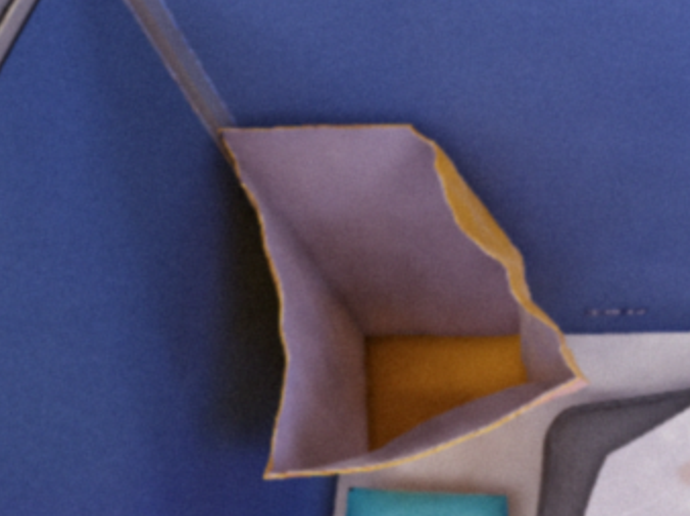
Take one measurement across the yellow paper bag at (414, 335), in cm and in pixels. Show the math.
True size ≈ 15.3 cm
Endpoints: (387, 124), (429, 452)
Size in pixels = √((429 - 387)² + (452 - 124)²) = 331 px
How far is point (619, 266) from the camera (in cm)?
42.4
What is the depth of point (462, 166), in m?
0.343
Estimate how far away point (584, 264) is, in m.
0.426
